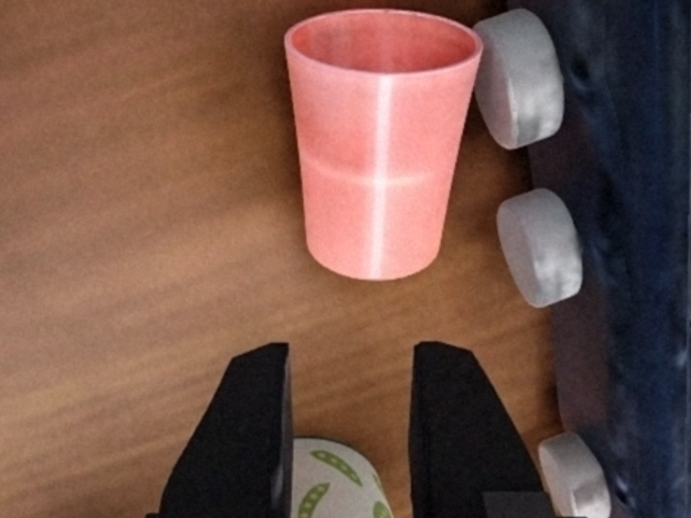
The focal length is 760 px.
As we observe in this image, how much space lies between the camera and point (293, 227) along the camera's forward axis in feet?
0.650

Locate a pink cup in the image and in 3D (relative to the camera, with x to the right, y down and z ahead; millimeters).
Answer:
(352,152), at (1, -22, 153)

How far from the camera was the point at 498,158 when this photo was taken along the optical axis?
202 millimetres

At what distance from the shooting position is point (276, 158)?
0.615ft

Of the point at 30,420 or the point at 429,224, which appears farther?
the point at 30,420

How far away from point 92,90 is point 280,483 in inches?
4.10

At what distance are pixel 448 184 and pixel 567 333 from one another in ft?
0.249

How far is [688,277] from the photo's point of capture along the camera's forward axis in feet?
0.581

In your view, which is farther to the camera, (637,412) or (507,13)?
(637,412)

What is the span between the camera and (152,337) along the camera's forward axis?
0.205 m

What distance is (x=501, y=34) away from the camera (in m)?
0.153

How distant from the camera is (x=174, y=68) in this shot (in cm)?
17.1

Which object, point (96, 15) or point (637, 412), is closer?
point (96, 15)

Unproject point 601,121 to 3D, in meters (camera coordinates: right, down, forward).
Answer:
(0.052, -0.028, 0.155)

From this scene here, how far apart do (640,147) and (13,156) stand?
0.450ft

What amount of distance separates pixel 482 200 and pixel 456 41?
0.172 feet

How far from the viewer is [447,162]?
161mm

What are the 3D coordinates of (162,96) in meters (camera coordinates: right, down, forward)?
(-0.042, -0.037, 0.173)
